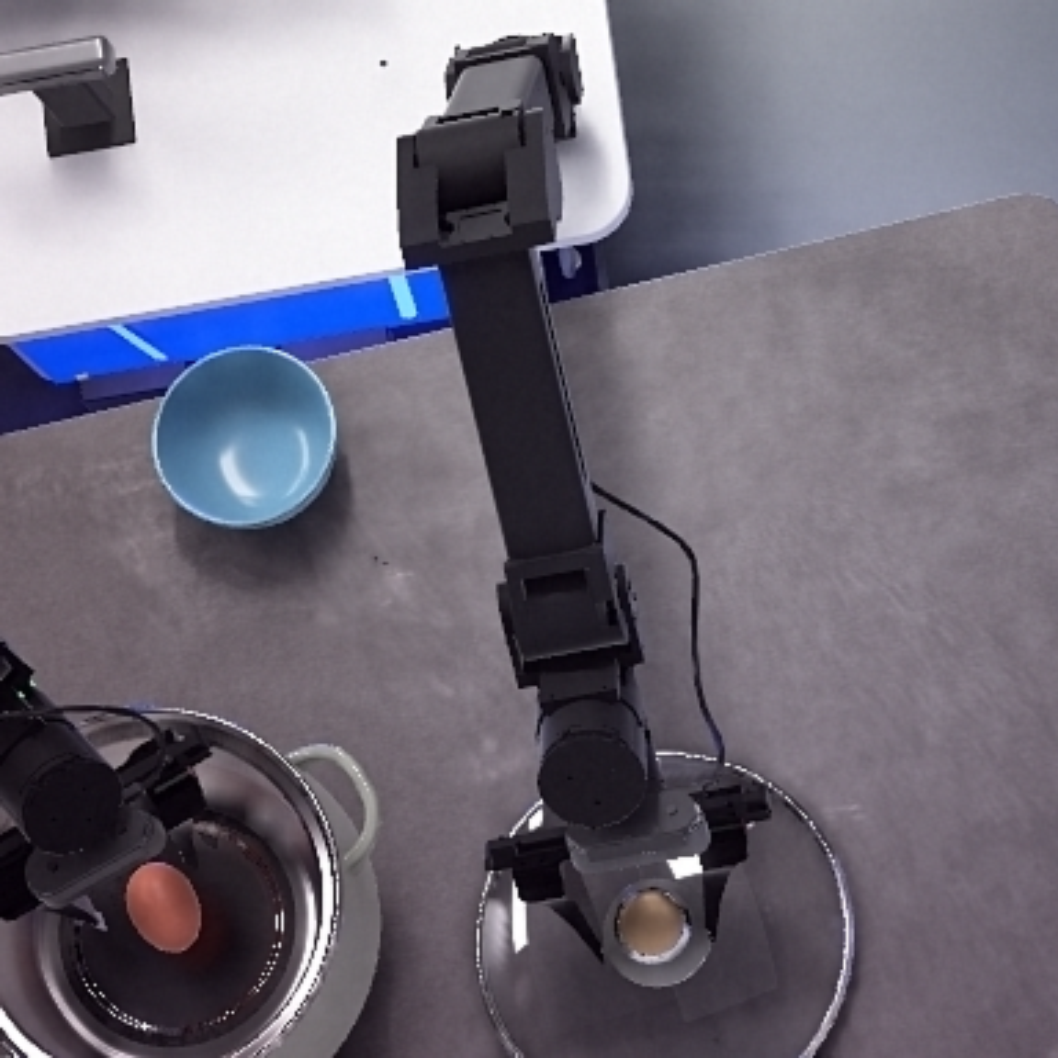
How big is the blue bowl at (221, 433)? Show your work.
Actual size ≈ 11.5 cm
Edge pixels: (152, 438), (335, 438)
Apparent size = 335 - 152 = 183 px
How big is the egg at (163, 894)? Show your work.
Actual size ≈ 5.3 cm
Edge pixels: (163, 863), (163, 950)
Apparent size = 950 - 863 = 87 px
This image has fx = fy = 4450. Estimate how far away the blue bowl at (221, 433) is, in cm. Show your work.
Depth = focal length · actual size / apparent size = 4450 · 11.5 / 183 = 279.6 cm
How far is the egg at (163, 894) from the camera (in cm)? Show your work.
Depth = focal length · actual size / apparent size = 4450 · 5.3 / 87 = 271.1 cm
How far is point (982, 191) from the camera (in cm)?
363.9
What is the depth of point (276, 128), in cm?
290.8
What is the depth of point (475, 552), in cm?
281.7
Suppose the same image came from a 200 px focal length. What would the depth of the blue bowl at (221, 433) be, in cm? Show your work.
Depth = focal length · actual size / apparent size = 200 · 11.5 / 183 = 12.6 cm
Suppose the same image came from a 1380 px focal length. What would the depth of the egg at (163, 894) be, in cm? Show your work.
Depth = focal length · actual size / apparent size = 1380 · 5.3 / 87 = 84.1 cm
